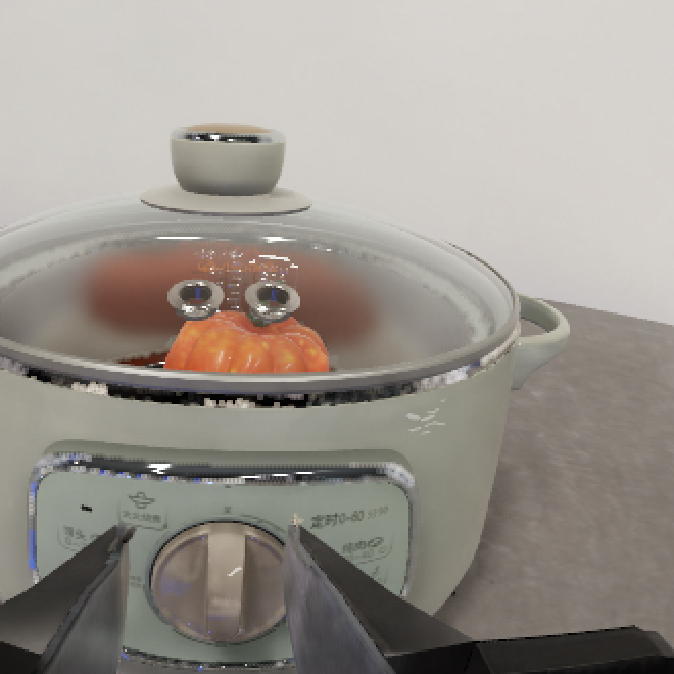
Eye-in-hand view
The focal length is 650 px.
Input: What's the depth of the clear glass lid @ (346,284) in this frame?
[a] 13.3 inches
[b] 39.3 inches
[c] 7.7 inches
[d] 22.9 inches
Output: [c] 7.7 inches
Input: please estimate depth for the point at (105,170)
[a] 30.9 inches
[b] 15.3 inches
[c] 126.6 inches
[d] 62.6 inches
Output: [a] 30.9 inches
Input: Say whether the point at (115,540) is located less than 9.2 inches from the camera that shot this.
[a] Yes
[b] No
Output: [a] Yes
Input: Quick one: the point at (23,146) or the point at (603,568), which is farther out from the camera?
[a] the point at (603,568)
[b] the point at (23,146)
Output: [b] the point at (23,146)
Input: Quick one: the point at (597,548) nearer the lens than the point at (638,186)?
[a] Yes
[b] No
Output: [a] Yes
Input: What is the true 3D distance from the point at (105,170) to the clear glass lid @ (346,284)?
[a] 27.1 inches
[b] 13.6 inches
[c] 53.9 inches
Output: [a] 27.1 inches
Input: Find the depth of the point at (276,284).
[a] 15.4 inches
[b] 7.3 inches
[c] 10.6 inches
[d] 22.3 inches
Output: [b] 7.3 inches
